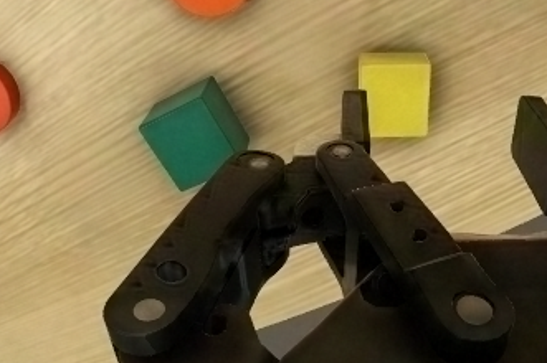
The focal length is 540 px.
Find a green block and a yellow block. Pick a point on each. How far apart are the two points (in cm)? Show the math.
Green block: pixel (190, 152), depth ≈ 21.6 cm
Yellow block: pixel (379, 73), depth ≈ 21.0 cm
Offset in the image plane ≈ 8.2 cm
Depth offset = 21.6 - 21.0 = 0.6 cm
Straight-line distance = sqrt(offset in the image plane^2 + depth offset^2) = sqrt(8.2^2 + 0.6^2) = 8.2 cm
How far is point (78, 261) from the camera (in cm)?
27.6
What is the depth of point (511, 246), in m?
0.096
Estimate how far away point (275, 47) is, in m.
0.221
